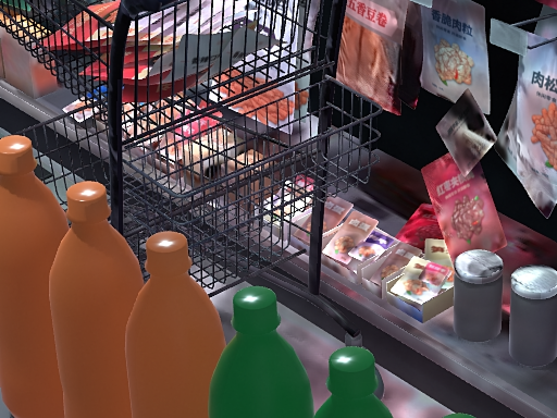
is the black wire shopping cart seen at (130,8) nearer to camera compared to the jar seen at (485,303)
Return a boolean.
true
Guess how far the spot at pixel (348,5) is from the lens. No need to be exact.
The depth is 12 feet.
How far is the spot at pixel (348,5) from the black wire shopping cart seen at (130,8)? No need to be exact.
approx 3 feet
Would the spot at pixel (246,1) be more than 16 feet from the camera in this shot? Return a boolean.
false
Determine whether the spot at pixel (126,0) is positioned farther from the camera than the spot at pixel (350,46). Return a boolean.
false
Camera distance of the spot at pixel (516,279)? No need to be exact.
It's roughly 11 feet from the lens.
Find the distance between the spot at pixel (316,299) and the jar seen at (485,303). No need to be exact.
Roughly 1 foot.
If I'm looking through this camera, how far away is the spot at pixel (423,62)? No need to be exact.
Roughly 11 feet from the viewpoint.
